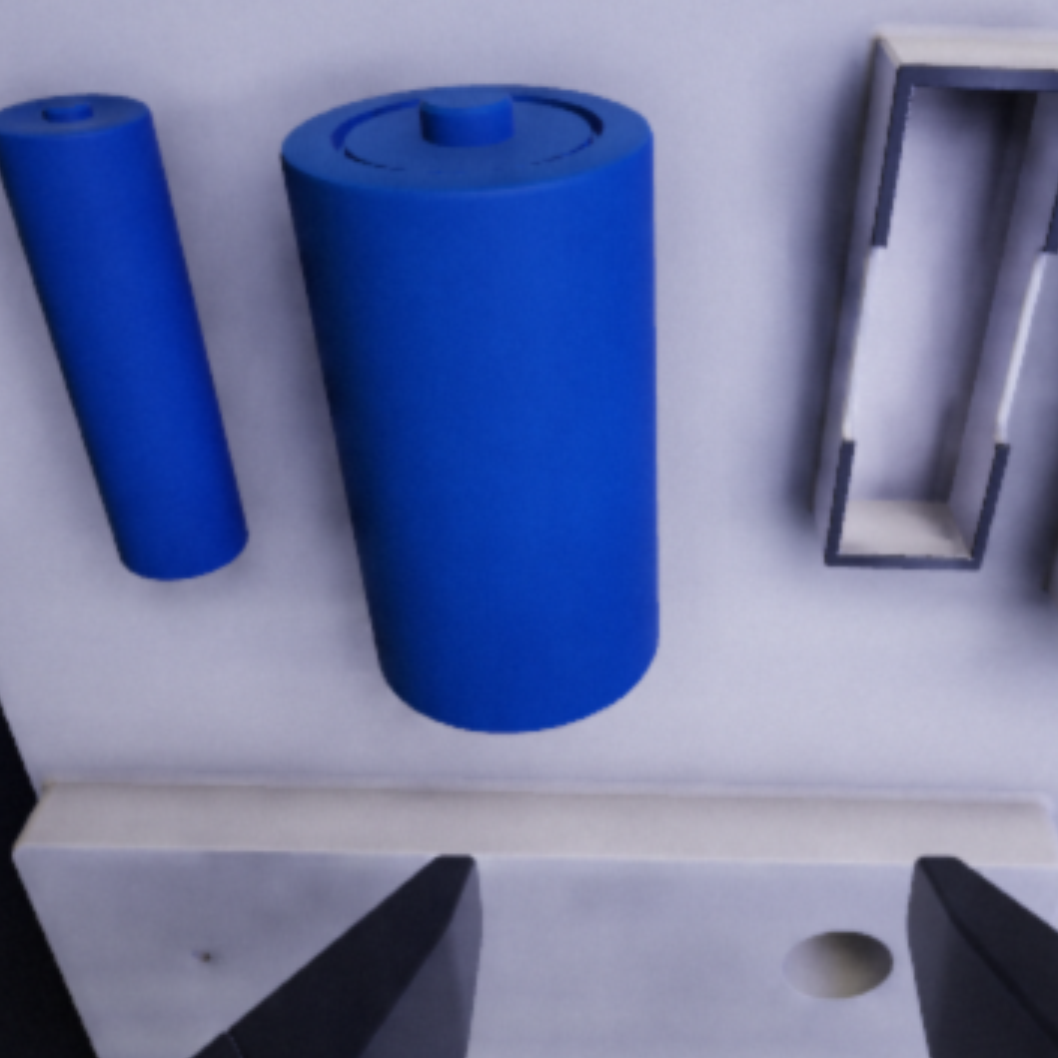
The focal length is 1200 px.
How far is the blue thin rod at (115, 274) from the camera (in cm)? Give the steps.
Actual span ≈ 5.1 cm
Edge pixels: (60, 96), (209, 572)
Span in the image = √((209 − 60)² + (572 − 96)²) = 499 px
Distance = focal length × actual span ÷ span in the image = 1200 × 5.1 ÷ 499 = 12.3 cm
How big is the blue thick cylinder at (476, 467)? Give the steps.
Actual span ≈ 6.2 cm
Edge pixels: (464, 84), (485, 733)
Span in the image = √((485 − 464)² + (733 − 84)²) = 649 px
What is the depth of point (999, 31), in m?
0.117
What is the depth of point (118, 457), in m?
0.128
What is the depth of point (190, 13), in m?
0.116
